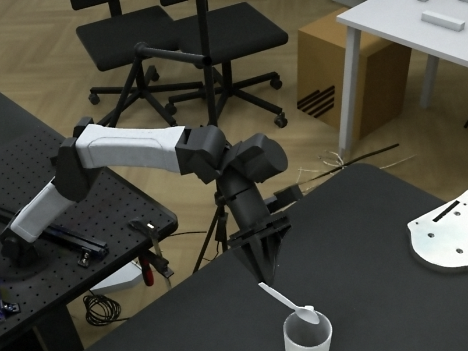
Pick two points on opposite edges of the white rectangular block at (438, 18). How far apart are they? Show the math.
Physical span ~ 16.3 cm
Edge pixels: (422, 14), (464, 27)
Span in pixels = sqrt((464 - 422)**2 + (27 - 14)**2) = 44 px
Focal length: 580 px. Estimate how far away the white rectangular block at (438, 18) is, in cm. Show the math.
Depth = focal length * physical span / span in pixels = 580 * 16.3 / 44 = 214.9 cm
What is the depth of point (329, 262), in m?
1.30
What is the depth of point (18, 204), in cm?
143.2
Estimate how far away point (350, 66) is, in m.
2.40
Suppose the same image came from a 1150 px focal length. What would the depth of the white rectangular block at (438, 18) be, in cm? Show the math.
Depth = focal length * physical span / span in pixels = 1150 * 16.3 / 44 = 426.0 cm
